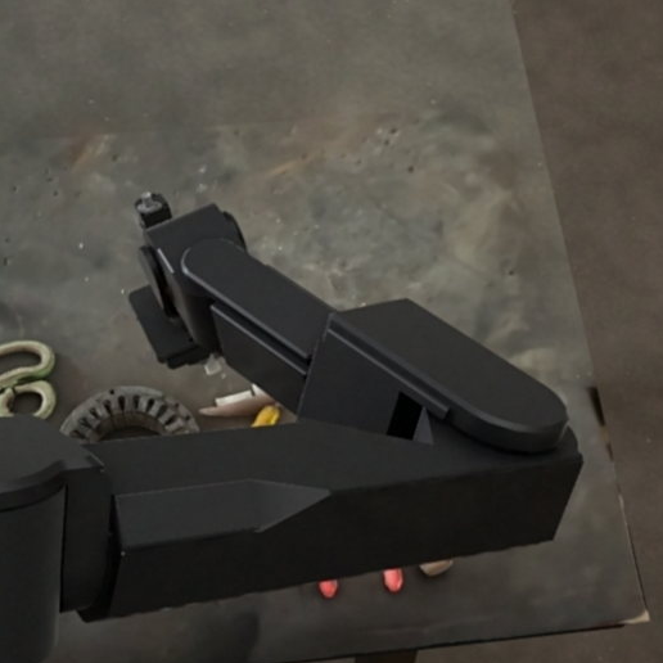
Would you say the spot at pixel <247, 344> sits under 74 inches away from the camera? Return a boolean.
True
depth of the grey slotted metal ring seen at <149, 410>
53.9 inches
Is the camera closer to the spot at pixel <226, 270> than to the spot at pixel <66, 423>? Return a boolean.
True
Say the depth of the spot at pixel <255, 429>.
34.5 inches
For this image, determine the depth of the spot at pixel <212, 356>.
52.1 inches
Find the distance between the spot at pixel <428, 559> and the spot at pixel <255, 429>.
5.4 inches
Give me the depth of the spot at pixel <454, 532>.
36.0 inches
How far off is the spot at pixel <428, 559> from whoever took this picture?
36.0 inches
